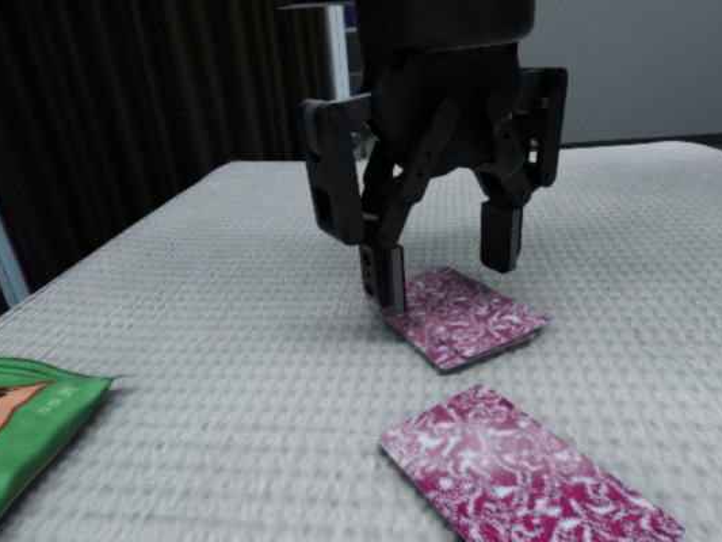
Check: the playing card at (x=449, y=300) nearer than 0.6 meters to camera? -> yep
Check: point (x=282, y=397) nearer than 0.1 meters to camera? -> nope
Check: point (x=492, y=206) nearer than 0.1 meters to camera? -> nope
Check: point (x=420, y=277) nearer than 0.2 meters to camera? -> nope
